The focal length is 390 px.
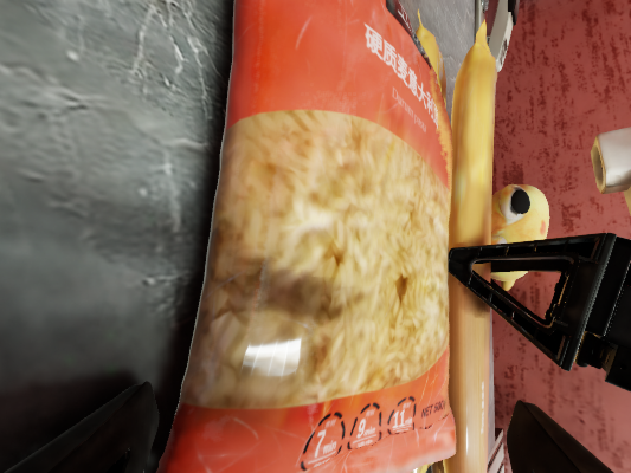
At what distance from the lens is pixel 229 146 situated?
115mm

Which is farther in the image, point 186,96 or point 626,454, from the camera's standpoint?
point 626,454

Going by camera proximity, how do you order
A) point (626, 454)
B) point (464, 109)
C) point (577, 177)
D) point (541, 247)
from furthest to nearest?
point (577, 177), point (626, 454), point (464, 109), point (541, 247)

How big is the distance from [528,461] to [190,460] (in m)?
0.081

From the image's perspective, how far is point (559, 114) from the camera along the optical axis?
23.79 inches

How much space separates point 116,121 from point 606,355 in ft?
0.791

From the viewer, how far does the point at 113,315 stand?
0.318 ft

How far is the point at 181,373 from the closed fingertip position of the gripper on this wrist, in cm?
4.5

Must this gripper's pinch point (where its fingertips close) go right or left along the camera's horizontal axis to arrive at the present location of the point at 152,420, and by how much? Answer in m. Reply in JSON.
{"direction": "left", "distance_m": 0.045}

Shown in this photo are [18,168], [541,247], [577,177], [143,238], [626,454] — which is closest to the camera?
[18,168]

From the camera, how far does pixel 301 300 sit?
111 mm

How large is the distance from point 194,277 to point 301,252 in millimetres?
33

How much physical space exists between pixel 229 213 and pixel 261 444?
0.064 metres

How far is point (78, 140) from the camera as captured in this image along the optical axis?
0.303 ft

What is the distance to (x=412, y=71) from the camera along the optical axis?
161 mm

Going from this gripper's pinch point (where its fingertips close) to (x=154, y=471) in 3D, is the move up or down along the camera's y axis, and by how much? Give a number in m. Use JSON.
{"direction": "down", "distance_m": 0.017}

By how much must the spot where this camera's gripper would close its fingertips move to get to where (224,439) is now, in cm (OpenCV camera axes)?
(-2.8, 1.0, 0.9)

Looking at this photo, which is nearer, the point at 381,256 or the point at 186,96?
the point at 186,96

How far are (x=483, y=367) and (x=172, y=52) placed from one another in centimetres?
21.7

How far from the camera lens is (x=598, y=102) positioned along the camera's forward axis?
0.577 meters

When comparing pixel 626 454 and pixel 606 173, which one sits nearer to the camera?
pixel 606 173

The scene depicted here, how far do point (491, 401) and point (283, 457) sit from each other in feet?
1.612

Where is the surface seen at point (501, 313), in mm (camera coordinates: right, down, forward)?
(97, 41, 202)

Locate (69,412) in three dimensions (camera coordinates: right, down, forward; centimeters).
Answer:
(-5.3, 3.8, 8.8)

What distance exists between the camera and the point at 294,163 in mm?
114

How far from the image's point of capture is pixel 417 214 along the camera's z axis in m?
0.169

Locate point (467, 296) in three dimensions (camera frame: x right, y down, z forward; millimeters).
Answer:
(87, 34, 222)
